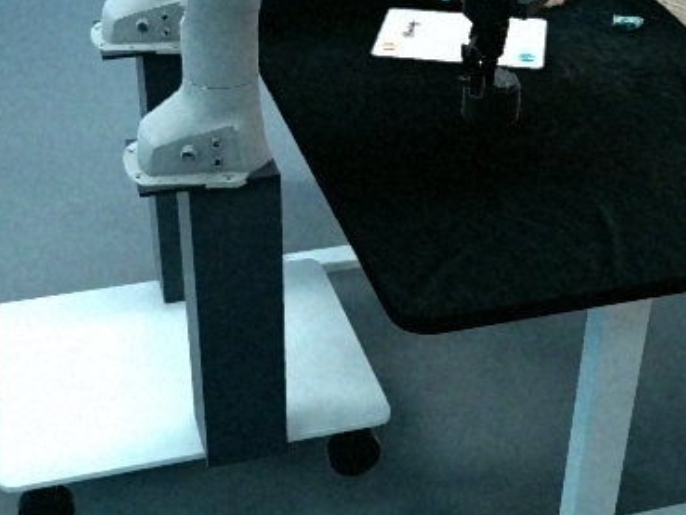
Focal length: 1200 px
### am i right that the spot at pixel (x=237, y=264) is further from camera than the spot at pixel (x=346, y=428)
no

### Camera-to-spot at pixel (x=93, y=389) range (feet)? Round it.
7

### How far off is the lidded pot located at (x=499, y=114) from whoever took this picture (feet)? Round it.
6

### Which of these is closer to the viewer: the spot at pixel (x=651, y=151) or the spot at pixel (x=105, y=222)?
spot at pixel (x=651, y=151)

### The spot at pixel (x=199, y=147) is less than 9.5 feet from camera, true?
yes

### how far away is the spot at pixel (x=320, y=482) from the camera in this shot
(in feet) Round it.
7

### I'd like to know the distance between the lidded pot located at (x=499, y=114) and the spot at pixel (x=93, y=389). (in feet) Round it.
3

